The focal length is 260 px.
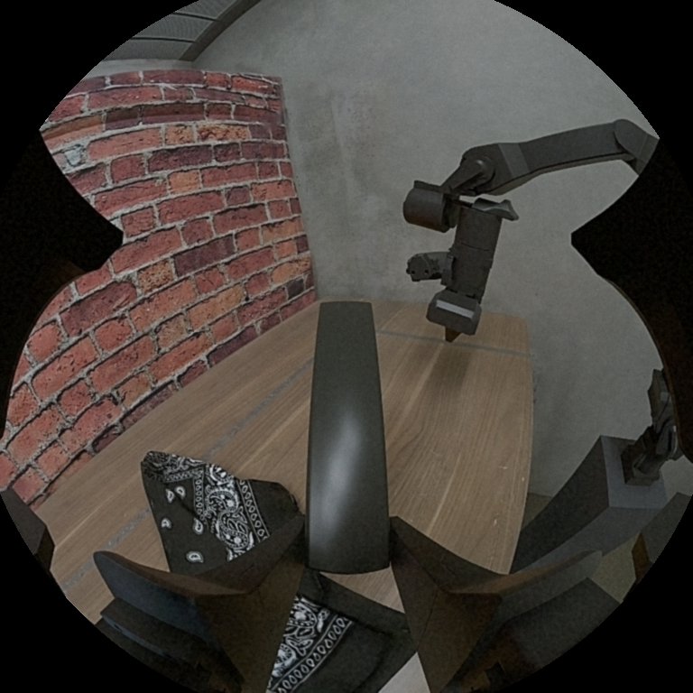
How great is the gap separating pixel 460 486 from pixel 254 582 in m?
0.321

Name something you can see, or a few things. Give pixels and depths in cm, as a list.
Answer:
- black stapler (354, 511): 7.7 cm

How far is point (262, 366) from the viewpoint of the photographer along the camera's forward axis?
0.613 meters

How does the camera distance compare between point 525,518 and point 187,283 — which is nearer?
point 187,283

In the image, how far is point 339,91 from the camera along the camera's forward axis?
1.839ft

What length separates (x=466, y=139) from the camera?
1.603 ft

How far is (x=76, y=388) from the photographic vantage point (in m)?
0.330

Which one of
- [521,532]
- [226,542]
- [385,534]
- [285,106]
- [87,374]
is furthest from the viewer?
[285,106]

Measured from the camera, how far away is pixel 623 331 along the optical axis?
0.456m

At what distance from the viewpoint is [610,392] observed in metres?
0.541

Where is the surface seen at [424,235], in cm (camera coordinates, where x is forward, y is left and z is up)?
(70.6, -23.4, 33.4)

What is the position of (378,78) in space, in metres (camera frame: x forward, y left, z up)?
(0.483, -0.098, 0.820)

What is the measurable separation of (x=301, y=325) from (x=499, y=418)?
0.611 meters

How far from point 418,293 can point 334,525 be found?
31.95 inches

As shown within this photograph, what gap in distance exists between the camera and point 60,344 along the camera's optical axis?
29.0 cm

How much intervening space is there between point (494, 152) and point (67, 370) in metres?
0.784

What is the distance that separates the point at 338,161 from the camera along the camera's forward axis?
71.3 centimetres

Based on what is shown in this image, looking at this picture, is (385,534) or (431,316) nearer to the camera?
(385,534)
